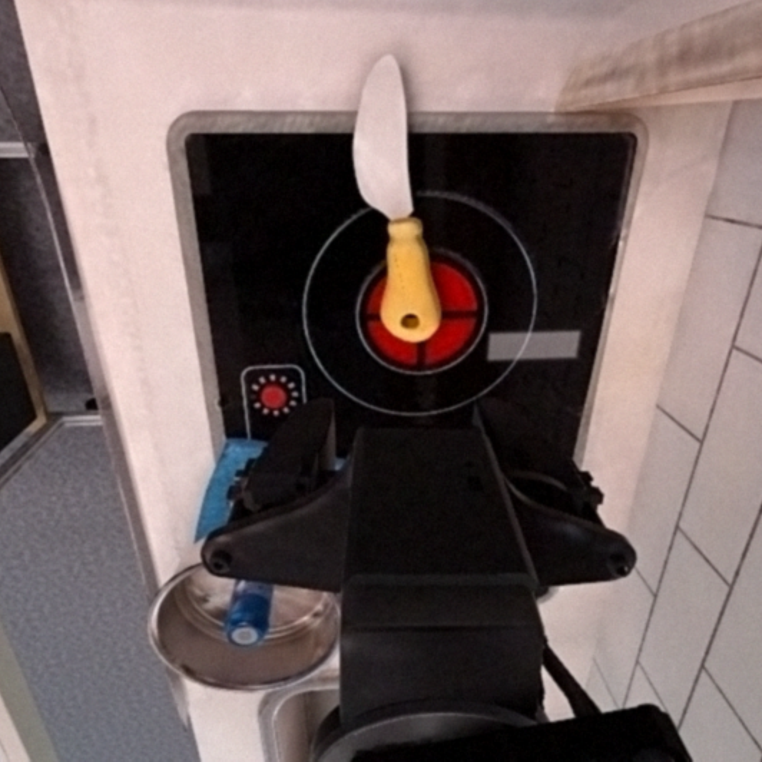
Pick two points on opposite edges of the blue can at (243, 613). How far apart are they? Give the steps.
Real size ≈ 2.1 cm
Edge pixels: (228, 611), (270, 617)
Size in the image = √((270 − 228)² + (617 − 611)²) = 42 px
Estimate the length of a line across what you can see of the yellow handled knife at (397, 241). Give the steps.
Real size ≈ 10.6 cm
Edge pixels: (369, 71), (414, 342)
Size in the image = √((414 − 369)² + (342 − 71)²) = 275 px
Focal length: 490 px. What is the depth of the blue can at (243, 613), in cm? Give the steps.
Depth = focal length × real size ÷ size in the image = 490 × 2.1 ÷ 42 = 24.5 cm
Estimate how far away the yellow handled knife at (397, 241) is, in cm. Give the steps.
Depth = focal length × real size ÷ size in the image = 490 × 10.6 ÷ 275 = 18.9 cm
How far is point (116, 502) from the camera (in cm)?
102.2
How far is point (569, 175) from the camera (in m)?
0.21
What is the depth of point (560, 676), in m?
0.10
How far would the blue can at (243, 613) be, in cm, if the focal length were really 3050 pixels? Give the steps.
Depth = focal length × real size ÷ size in the image = 3050 × 2.1 ÷ 42 = 152.5 cm
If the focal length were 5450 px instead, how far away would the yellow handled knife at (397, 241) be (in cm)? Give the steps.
Depth = focal length × real size ÷ size in the image = 5450 × 10.6 ÷ 275 = 210.1 cm
